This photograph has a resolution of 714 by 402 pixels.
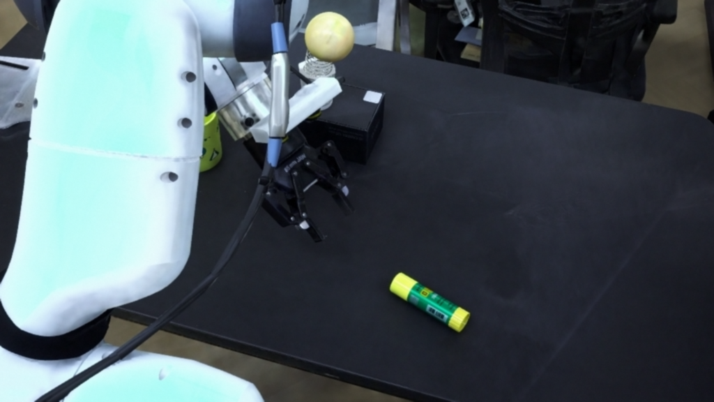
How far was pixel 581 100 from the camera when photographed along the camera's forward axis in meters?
1.447

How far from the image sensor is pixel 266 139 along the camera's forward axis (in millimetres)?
1000

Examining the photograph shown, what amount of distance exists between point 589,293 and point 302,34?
75.0cm

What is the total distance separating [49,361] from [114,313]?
627 mm

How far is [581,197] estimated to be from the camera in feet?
4.212

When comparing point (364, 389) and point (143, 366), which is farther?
point (364, 389)

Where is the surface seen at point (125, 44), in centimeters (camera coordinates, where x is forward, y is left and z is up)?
(48.2, 13.9, 9.4)

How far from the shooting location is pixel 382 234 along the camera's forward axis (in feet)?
3.995

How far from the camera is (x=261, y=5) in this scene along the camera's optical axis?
0.561 m

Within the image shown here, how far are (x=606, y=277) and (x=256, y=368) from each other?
97.7 cm

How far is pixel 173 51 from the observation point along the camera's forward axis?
499 millimetres

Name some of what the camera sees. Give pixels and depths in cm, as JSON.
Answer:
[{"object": "toy", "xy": [328, 41], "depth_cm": 114.5}, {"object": "black box", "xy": [343, 108], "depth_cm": 129.7}]

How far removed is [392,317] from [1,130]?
72.8 cm

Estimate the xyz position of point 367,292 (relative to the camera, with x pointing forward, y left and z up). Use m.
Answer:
(1.143, -0.014, -0.130)

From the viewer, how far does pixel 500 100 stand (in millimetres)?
1441

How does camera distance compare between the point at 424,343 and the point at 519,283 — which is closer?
the point at 424,343

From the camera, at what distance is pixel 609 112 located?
142.8 centimetres

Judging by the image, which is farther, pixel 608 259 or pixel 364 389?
pixel 364 389
